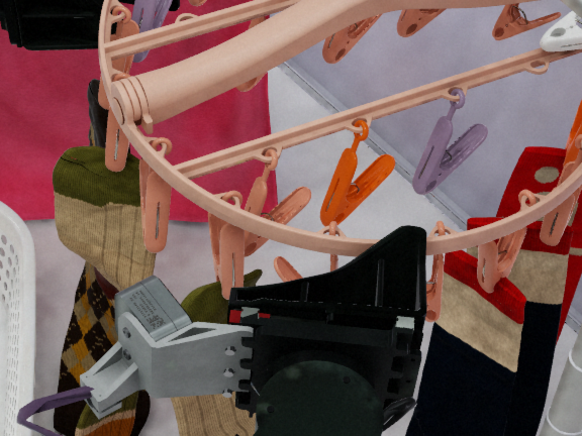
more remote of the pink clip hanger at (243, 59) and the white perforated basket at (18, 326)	The white perforated basket.
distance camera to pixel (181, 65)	89 cm.
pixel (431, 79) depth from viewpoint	139 cm.
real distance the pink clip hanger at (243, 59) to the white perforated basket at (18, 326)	33 cm.
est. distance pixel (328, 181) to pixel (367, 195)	44 cm.
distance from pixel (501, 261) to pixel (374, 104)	12 cm.
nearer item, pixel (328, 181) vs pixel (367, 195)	Pixel (367, 195).
